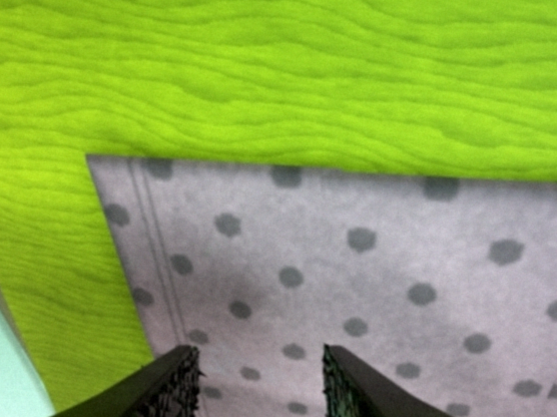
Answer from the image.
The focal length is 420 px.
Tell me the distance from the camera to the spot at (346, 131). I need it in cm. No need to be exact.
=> 10
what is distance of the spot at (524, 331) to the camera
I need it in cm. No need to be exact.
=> 12
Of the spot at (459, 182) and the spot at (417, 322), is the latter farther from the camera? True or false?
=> true
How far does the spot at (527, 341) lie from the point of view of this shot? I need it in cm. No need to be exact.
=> 12
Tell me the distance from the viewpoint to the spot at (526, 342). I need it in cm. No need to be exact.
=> 12
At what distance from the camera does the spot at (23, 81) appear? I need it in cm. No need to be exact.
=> 12
